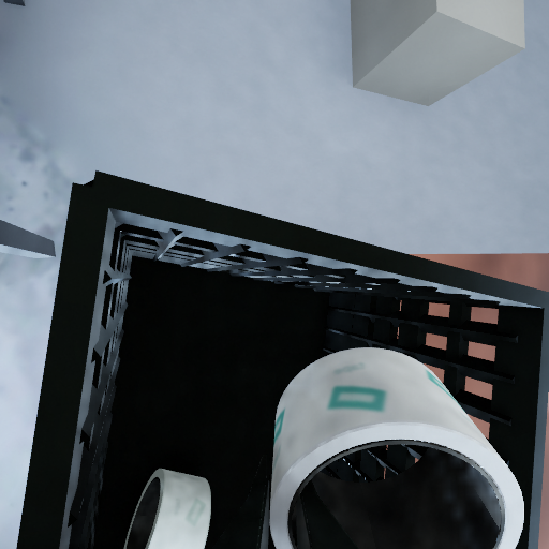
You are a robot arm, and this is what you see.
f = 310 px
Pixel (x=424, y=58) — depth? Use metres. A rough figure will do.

Close to 1.29 metres.

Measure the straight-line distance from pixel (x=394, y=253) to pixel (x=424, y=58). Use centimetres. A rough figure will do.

I get 154 centimetres.

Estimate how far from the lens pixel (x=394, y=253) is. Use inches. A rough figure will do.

It's 6 inches away.

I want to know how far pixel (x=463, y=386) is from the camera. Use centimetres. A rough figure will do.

It's roughly 27 centimetres from the lens.

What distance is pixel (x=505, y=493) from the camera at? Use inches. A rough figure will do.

I'd say 4 inches.

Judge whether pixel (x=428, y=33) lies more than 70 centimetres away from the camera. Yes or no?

yes

